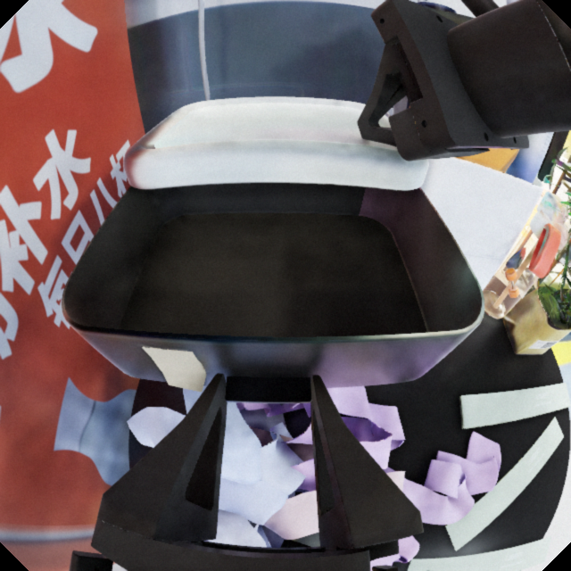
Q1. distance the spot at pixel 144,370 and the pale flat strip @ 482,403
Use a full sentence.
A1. A string stretched from the spot at pixel 144,370 to the pale flat strip @ 482,403 would measure 43.0 centimeters.

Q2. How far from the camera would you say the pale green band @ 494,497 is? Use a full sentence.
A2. The distance between the lens and the pale green band @ 494,497 is 20.3 centimeters.

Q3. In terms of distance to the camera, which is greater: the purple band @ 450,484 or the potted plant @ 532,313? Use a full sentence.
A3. For the purple band @ 450,484 versus the potted plant @ 532,313, the deeper object is the potted plant.

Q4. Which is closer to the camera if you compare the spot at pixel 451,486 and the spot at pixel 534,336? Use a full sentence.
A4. The nearer to the camera, of the spot at pixel 451,486 and the spot at pixel 534,336, is the spot at pixel 451,486.

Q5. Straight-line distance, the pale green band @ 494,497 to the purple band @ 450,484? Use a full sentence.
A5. The pale green band @ 494,497 and the purple band @ 450,484 are 11.1 centimeters apart.

